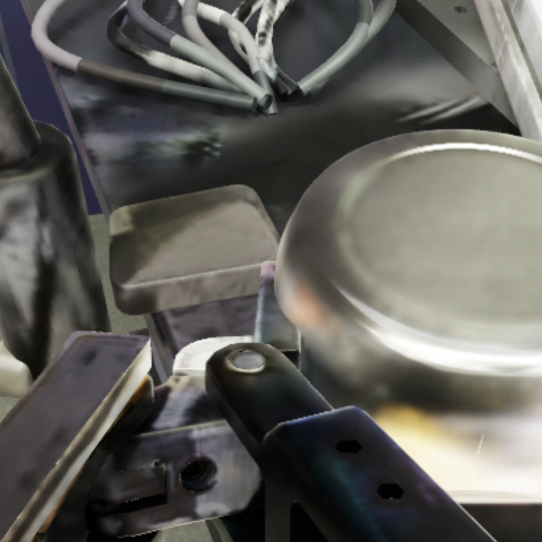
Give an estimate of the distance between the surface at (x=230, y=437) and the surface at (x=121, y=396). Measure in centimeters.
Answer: They're about 1.7 cm apart.
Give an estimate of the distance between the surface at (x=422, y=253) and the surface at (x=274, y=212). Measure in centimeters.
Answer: They're about 13.7 cm apart.
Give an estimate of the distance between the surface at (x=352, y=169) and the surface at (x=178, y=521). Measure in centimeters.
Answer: They're about 6.7 cm apart.
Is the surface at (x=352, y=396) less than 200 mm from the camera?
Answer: Yes.
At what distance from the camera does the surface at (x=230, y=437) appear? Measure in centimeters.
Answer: Roughly 12.0 cm from the viewpoint.
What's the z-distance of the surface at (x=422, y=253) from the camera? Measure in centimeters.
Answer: Roughly 13.9 cm from the viewpoint.
